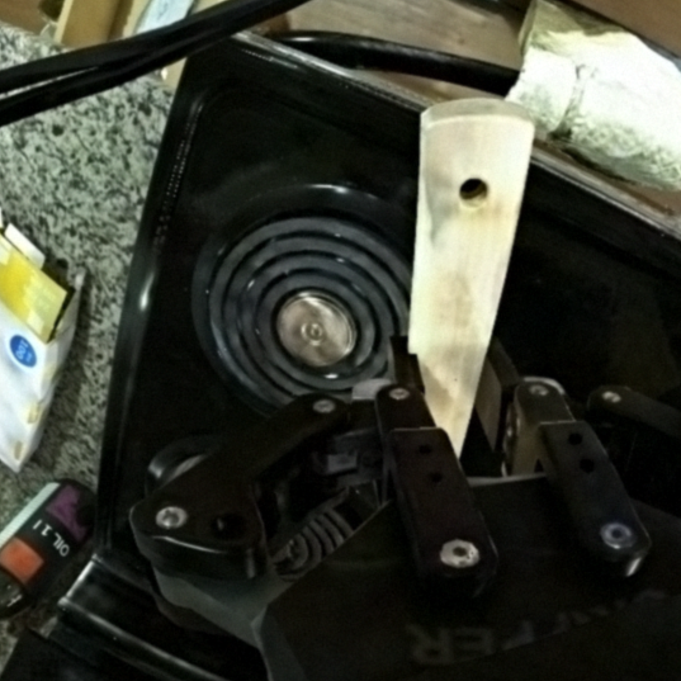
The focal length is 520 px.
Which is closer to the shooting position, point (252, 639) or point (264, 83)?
point (252, 639)

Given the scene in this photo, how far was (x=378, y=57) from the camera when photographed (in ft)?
1.032

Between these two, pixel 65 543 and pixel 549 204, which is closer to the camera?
pixel 549 204

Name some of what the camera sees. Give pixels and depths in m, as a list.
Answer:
- stove burner [316, 339]: 0.338 m
- wooden spoon [477, 235]: 0.123 m
- pale yellow towel [605, 131]: 0.299 m

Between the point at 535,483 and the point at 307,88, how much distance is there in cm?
25.2

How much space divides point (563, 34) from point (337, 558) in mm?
421

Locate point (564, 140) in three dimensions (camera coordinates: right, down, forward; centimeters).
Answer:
(16.3, -13.9, 32.6)

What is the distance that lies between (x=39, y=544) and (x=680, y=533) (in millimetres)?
614

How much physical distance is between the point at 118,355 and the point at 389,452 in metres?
0.347

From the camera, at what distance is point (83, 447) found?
1.821 feet

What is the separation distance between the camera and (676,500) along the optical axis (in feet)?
0.344

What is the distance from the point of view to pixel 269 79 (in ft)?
0.888

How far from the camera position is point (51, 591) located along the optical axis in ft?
1.813

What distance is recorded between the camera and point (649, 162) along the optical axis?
0.307 metres

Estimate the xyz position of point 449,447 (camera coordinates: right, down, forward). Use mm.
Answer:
(20, 21, 97)

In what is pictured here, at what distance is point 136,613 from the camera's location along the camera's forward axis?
52.4 centimetres

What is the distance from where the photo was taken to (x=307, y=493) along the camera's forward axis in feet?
0.407

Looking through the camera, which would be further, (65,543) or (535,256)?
(65,543)
